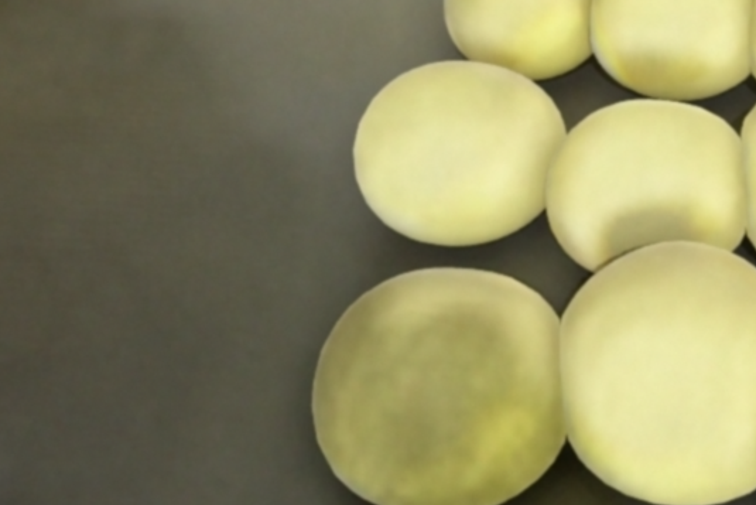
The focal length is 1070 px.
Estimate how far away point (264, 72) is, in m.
0.221
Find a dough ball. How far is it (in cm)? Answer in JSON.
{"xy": [708, 361], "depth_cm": 11.7}
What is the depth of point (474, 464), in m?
0.121
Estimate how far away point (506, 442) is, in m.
0.121
